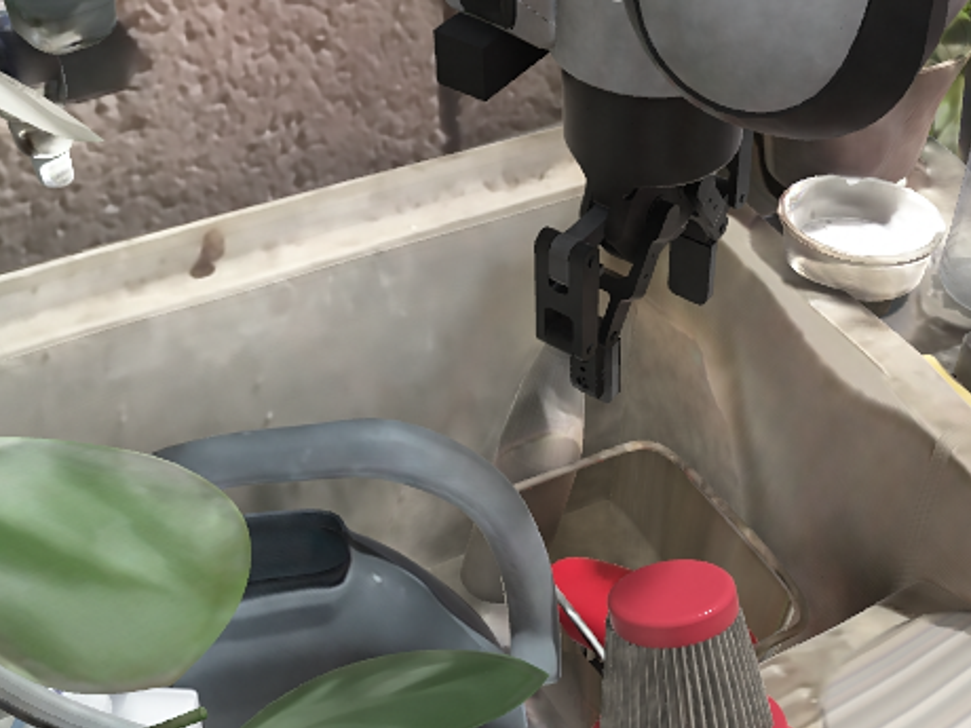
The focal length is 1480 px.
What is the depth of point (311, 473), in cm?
63.5
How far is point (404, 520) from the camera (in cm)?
88.2
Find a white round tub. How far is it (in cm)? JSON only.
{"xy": [885, 231], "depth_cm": 75.3}
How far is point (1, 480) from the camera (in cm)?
39.7
